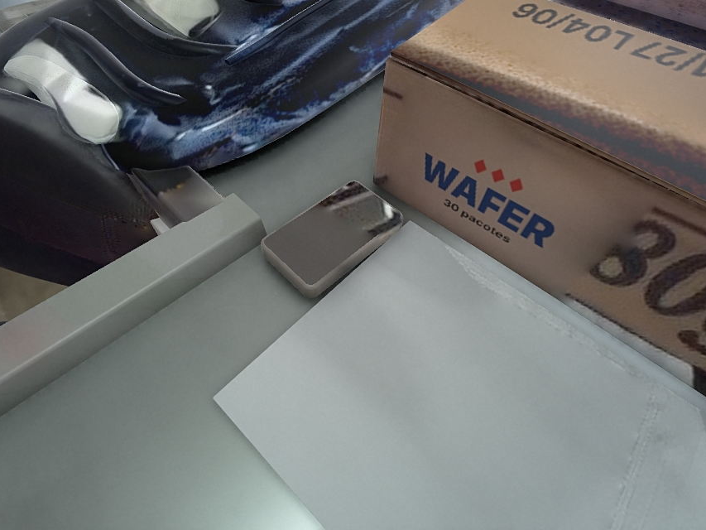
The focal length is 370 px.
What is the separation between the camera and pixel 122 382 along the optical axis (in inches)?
9.42

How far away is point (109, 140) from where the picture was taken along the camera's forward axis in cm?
33.0

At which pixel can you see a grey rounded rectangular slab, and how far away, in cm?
[354,216], 31.2 cm

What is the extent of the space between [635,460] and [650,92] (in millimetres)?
220

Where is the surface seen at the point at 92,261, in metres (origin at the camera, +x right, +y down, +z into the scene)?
(-0.317, -0.004, 0.440)

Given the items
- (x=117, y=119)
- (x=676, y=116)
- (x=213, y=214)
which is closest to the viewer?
(x=676, y=116)

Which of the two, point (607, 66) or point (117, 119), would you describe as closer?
point (607, 66)

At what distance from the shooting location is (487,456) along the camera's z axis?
0.226 metres

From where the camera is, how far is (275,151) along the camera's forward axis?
0.380 m

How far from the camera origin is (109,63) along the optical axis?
360 mm

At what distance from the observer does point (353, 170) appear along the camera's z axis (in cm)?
36.9

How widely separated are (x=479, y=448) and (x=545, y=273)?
138 millimetres

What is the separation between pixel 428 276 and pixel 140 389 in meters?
0.220

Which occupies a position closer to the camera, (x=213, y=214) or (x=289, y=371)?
(x=289, y=371)

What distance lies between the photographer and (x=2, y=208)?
1.223 feet

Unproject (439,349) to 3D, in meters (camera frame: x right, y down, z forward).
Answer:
(0.061, 0.060, 0.264)

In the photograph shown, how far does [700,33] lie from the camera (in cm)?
31.0

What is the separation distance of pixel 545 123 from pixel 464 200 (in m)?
0.088
